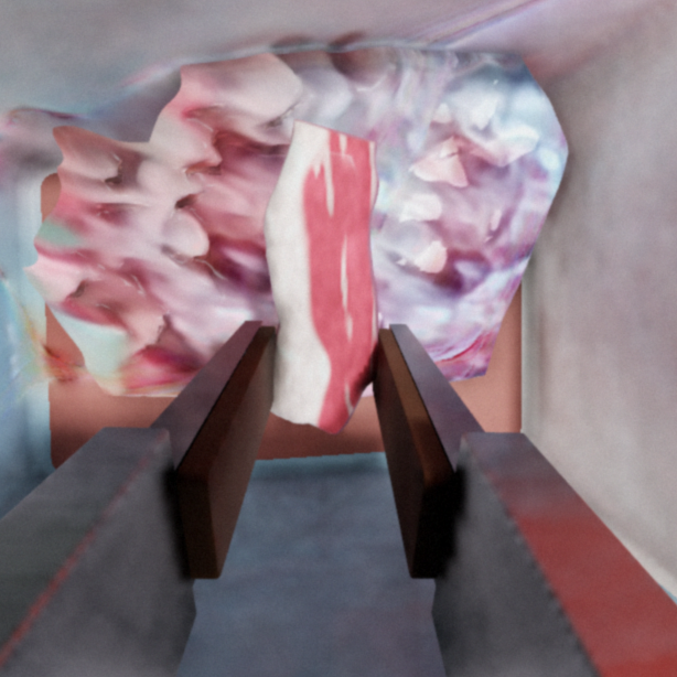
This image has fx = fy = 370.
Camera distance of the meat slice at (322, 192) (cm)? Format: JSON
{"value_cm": 6.2}
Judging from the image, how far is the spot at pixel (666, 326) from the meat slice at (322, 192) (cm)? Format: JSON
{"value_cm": 10.7}
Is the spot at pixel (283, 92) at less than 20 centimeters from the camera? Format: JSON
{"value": true}
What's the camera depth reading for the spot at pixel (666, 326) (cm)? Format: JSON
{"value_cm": 10.4}
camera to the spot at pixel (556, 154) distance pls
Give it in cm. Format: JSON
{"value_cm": 12.1}
